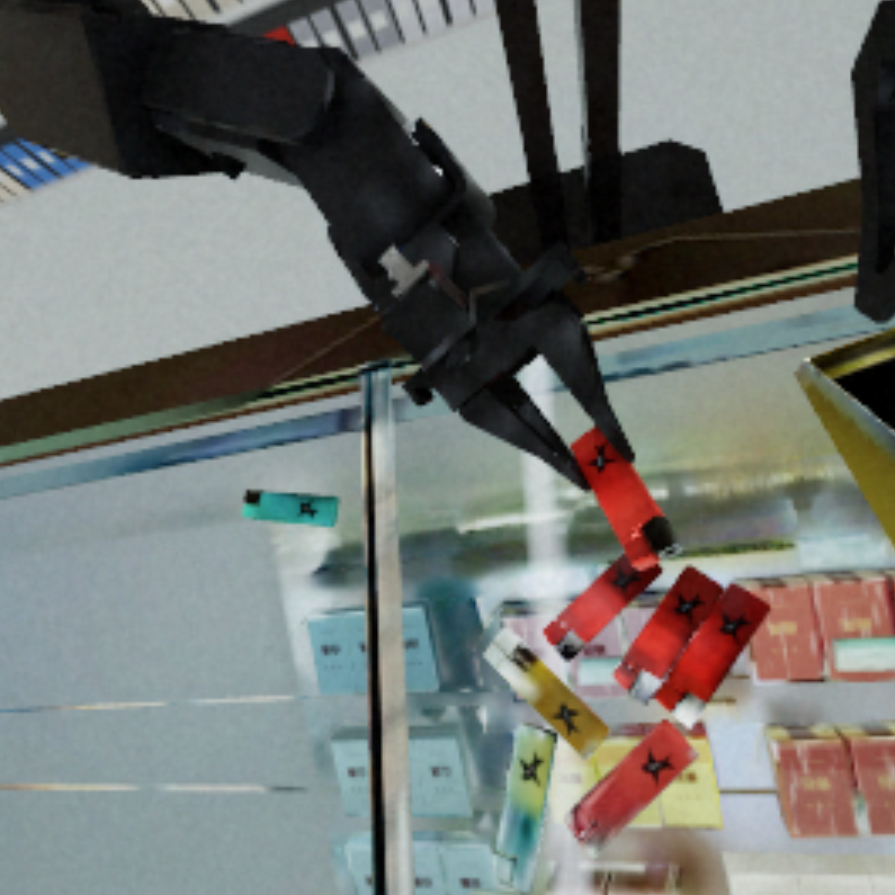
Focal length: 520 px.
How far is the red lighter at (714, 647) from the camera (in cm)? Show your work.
Real size ≈ 7.8 cm
Opposite edges: (672, 712), (750, 594)
Size in pixels = √((750 − 672)² + (712 − 594)²) = 141 px
Depth = focal length × real size / size in pixels = 520 × 7.8 / 141 = 28.8 cm
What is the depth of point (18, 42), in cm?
32.7
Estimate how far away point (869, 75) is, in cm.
15.6
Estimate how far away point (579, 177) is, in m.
1.23
